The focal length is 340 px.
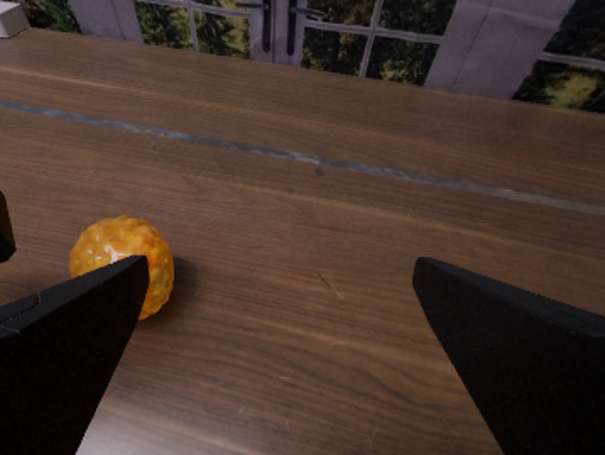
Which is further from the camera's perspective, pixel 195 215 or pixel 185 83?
pixel 185 83

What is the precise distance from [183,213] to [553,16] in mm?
616

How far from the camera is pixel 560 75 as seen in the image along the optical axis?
61.2 cm

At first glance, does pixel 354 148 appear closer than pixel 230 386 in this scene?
No

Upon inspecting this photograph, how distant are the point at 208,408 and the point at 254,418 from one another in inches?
1.55

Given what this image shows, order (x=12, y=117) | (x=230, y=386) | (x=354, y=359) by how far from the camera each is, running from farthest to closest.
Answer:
(x=12, y=117) > (x=354, y=359) > (x=230, y=386)

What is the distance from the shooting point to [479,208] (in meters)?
0.468

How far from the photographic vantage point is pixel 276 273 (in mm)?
372

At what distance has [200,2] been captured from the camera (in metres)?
0.599

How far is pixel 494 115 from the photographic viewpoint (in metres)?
0.614

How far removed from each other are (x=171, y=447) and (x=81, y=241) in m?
0.179

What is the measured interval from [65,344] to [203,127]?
1.649 ft

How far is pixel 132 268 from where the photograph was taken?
9.0 cm

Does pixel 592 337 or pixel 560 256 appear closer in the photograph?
pixel 592 337

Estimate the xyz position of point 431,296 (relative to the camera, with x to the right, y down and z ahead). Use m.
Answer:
(0.036, 0.020, 0.105)

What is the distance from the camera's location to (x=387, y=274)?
1.273ft

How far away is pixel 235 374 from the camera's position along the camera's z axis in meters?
0.302

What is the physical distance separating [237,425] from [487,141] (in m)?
0.534

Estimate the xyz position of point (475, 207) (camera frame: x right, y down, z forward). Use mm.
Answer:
(218, -27, 469)

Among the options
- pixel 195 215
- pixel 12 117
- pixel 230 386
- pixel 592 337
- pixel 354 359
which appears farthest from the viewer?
pixel 12 117

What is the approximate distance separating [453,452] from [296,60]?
0.641 metres

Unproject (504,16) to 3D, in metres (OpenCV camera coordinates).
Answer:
(0.304, -0.328, 0.560)

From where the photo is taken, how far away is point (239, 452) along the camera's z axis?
0.877 ft
